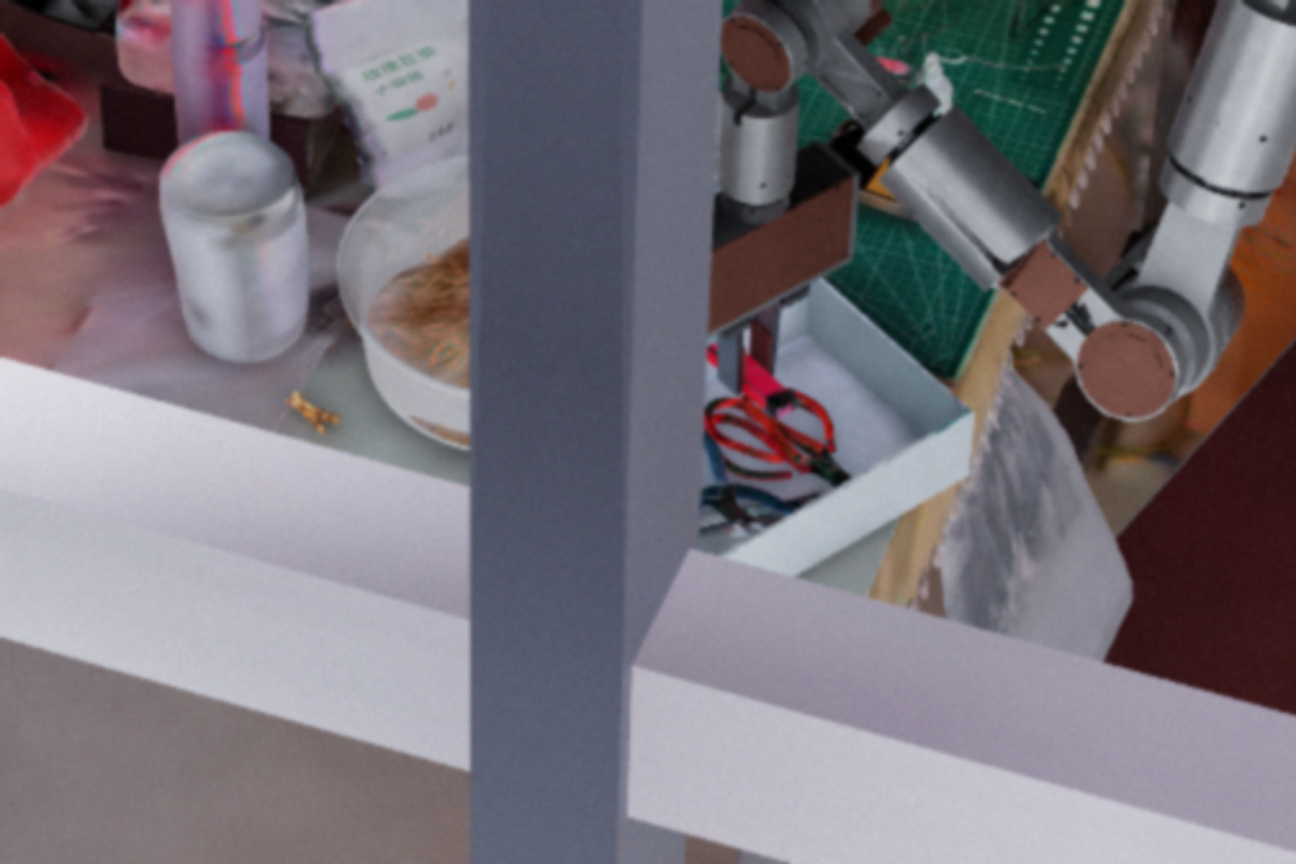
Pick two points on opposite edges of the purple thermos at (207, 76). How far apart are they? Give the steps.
Actual size ≈ 6.8 cm
Edge pixels: (172, 78), (267, 75)
Size in pixels = √((267 − 172)² + (78 − 75)²) = 95 px
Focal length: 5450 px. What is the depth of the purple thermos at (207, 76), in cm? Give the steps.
Distance from the camera = focal length × actual size / size in pixels = 5450 × 6.8 / 95 = 390.1 cm
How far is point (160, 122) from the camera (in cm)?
406.0
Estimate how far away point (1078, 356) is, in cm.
365.5
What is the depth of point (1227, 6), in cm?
355.0
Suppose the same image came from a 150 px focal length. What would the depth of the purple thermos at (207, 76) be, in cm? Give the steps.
Distance from the camera = focal length × actual size / size in pixels = 150 × 6.8 / 95 = 10.7 cm
